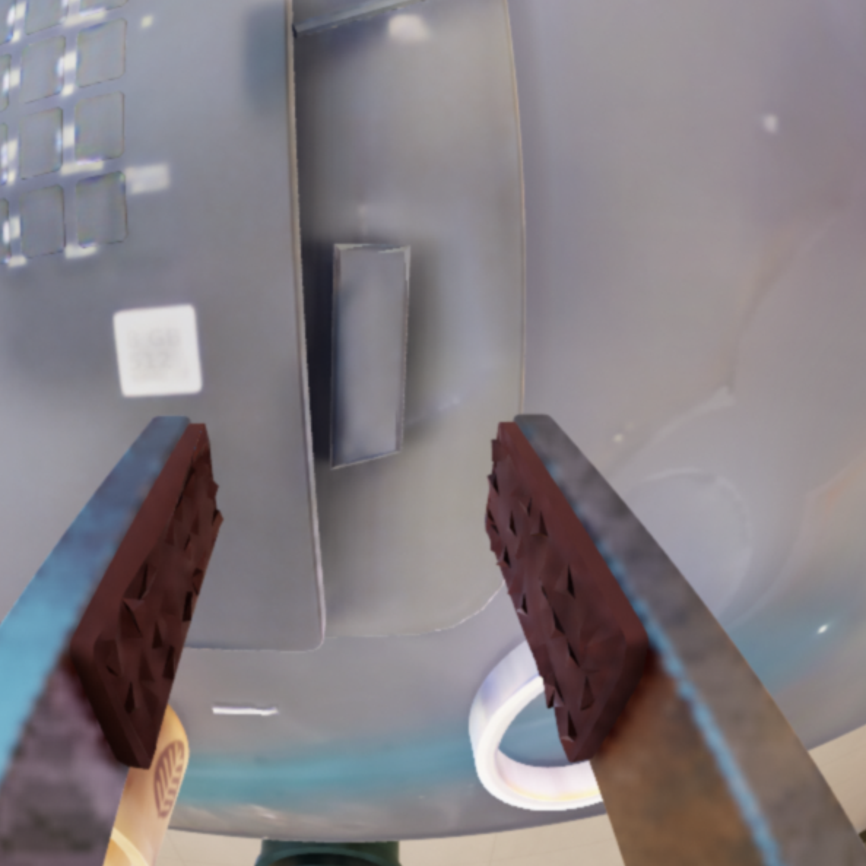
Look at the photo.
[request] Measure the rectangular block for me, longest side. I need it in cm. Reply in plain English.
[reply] Looks like 4.9 centimetres.
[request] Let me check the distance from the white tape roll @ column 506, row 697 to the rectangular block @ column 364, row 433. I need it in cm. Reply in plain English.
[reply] approx 10.4 centimetres
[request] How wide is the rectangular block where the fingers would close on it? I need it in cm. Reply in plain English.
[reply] Approximately 1.6 centimetres.
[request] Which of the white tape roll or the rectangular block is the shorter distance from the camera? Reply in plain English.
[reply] Pretty sure it's the rectangular block.
